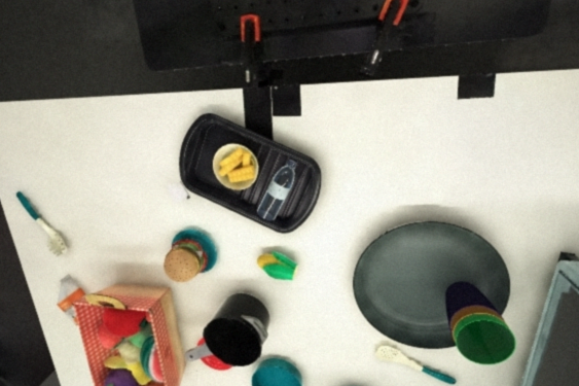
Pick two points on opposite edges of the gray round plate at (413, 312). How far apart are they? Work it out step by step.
Real size: about 25.2 cm
Opposite edges: (369, 323), (489, 242)
Size in pixels = sqrt((489 - 369)^2 + (323 - 242)^2) = 145 px
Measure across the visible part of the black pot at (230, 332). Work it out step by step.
Real size: about 12.1 cm
Opposite edges: (210, 320), (260, 356)
Size in pixels = sqrt((260 - 210)^2 + (356 - 320)^2) = 62 px
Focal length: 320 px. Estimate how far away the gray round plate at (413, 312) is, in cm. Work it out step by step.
Distance = focal length * real size / size in pixels = 320 * 25.2 / 145 = 55.6 cm
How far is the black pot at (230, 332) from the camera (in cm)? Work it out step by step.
Distance = focal length * real size / size in pixels = 320 * 12.1 / 62 = 62.5 cm
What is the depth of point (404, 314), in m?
0.606
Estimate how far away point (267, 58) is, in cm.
50.9
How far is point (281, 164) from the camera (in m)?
0.572
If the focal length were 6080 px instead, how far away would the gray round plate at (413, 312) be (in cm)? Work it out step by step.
Distance = focal length * real size / size in pixels = 6080 * 25.2 / 145 = 1056.7 cm
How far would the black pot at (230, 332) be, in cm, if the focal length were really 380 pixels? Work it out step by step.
Distance = focal length * real size / size in pixels = 380 * 12.1 / 62 = 74.2 cm
